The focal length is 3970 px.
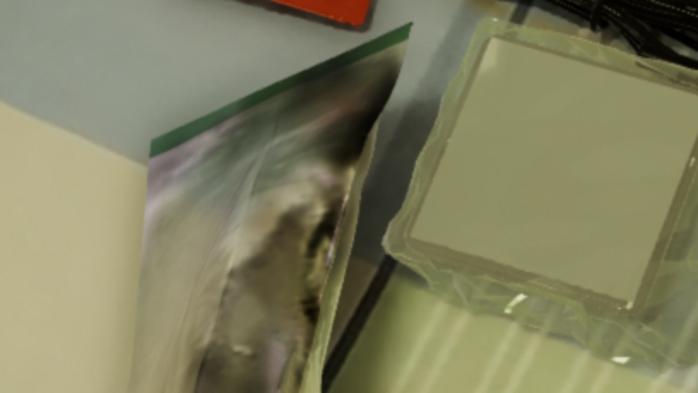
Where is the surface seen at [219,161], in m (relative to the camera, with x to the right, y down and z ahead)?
(-0.029, -0.008, 0.883)

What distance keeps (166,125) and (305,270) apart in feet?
0.334

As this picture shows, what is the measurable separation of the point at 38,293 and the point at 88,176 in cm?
3.1

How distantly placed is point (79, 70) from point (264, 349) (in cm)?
13.1

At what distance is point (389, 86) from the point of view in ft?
2.786

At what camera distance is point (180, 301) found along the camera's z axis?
85.7 centimetres

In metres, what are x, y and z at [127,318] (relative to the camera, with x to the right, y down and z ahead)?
(-0.050, 0.028, 0.895)

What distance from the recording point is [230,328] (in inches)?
32.24

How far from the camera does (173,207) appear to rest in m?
0.890

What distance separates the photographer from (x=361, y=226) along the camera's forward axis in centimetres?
90.0

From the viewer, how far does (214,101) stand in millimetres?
916

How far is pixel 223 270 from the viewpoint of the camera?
829mm

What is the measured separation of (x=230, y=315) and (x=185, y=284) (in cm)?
4.0

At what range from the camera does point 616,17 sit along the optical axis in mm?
896
